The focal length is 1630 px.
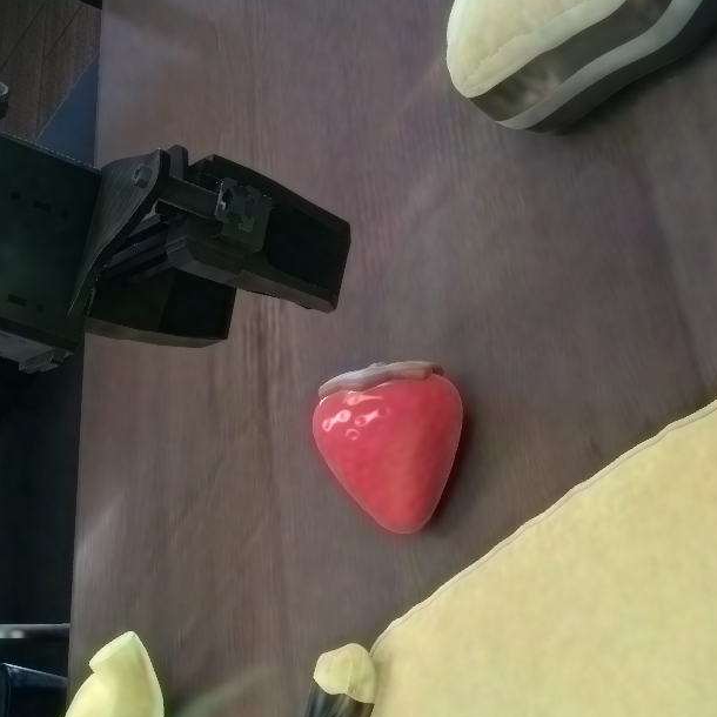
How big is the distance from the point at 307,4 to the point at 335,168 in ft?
0.335

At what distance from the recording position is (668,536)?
0.372 metres

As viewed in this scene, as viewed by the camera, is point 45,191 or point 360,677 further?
point 360,677

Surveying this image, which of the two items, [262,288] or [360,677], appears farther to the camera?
[360,677]

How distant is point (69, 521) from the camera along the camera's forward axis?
775mm

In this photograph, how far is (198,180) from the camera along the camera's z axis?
0.386m

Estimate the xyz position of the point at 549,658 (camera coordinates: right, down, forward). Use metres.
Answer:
(0.046, 0.072, 0.395)

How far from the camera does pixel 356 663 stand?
17.79 inches

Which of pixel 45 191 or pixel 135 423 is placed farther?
pixel 135 423

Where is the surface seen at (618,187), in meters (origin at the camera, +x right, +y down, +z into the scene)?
(0.069, -0.046, 0.433)

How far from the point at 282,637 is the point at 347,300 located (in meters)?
0.112

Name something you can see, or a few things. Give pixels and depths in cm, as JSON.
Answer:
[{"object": "red strawberry", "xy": [406, 473], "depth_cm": 44.2}, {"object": "toy cake slice", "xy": [550, 47], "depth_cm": 42.6}]

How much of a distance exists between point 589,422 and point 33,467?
485 mm

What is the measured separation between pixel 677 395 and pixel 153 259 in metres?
0.138

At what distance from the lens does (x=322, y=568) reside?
0.505 meters

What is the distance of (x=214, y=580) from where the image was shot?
1.855 feet

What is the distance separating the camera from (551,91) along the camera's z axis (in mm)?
436

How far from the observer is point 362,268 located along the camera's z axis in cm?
54.3
